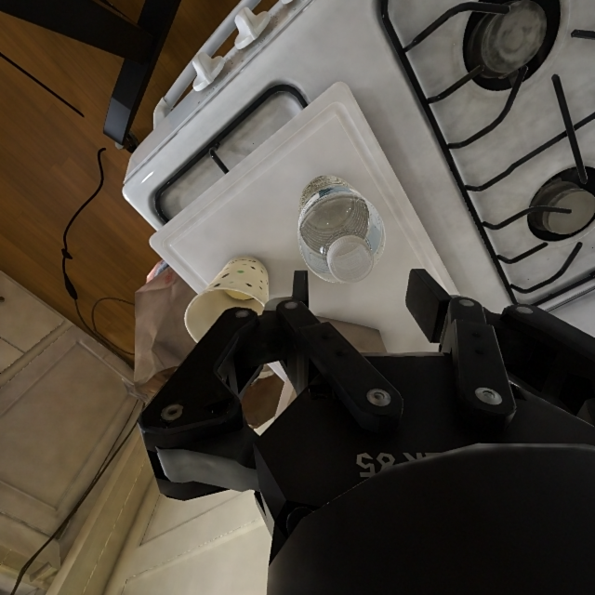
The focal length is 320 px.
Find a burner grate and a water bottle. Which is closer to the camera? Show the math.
Burner grate: at (482, 7), depth: about 29.7 cm
Water bottle: at (325, 217), depth: about 21.1 cm
Depths: 21.1 < 29.7
Answer: water bottle
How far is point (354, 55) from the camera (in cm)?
33.7
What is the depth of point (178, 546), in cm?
93.7
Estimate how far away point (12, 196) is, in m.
1.316
